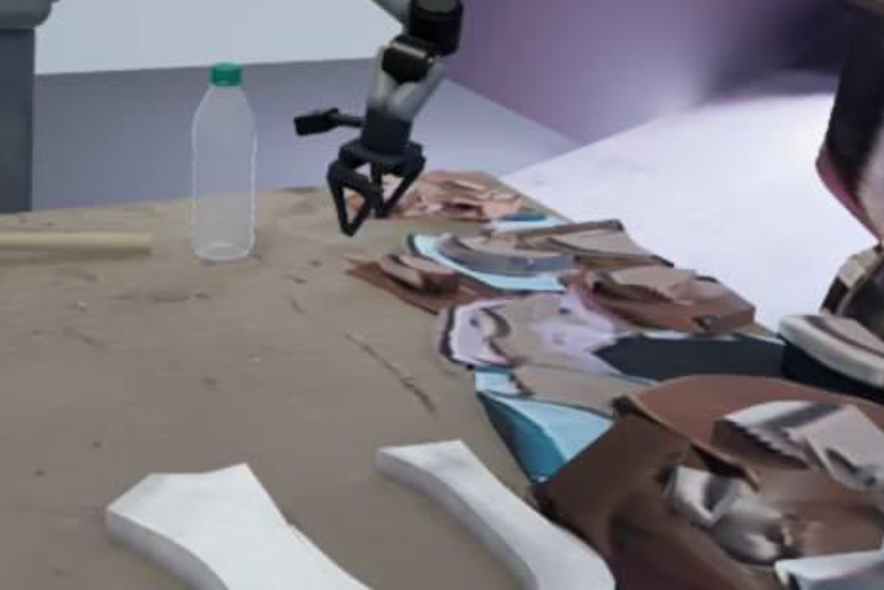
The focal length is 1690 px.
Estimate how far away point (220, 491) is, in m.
1.406
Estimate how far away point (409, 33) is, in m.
1.965
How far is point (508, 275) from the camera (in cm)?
200.3
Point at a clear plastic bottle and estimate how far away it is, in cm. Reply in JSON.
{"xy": [216, 209], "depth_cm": 196.9}
